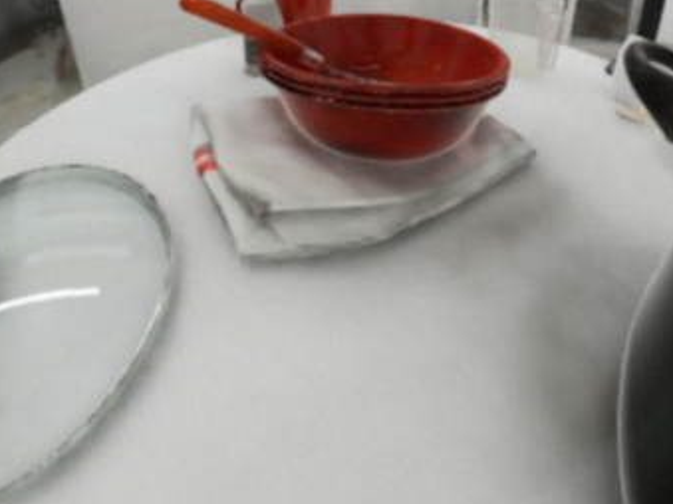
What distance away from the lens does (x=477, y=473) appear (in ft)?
0.47

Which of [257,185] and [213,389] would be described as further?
[257,185]

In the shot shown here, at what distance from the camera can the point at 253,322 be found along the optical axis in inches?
7.57

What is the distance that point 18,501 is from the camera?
0.12 metres

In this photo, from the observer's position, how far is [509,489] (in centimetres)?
13.8

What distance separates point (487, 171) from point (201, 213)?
17.5 centimetres

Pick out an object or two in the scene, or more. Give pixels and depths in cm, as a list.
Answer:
- clear cup (517, 16): 37.3 cm
- white towel (280, 181): 22.7 cm
- stacked red bowl (429, 135): 24.1 cm
- red-handled spoon (185, 2): 23.0 cm

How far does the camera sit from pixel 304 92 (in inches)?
8.99

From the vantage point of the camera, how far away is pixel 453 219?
0.24 metres

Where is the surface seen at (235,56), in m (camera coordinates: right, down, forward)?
(-0.107, -0.214, 0.446)

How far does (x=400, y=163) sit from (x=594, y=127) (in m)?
0.21

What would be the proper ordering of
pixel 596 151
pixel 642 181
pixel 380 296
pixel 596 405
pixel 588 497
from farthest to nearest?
1. pixel 596 151
2. pixel 642 181
3. pixel 380 296
4. pixel 596 405
5. pixel 588 497

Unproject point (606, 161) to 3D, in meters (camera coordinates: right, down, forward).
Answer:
(0.210, -0.071, 0.300)

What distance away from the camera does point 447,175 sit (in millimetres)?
261

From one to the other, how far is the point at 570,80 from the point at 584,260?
0.30 m

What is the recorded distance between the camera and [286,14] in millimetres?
420

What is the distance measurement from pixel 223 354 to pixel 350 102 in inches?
5.38

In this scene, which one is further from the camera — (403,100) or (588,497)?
(403,100)
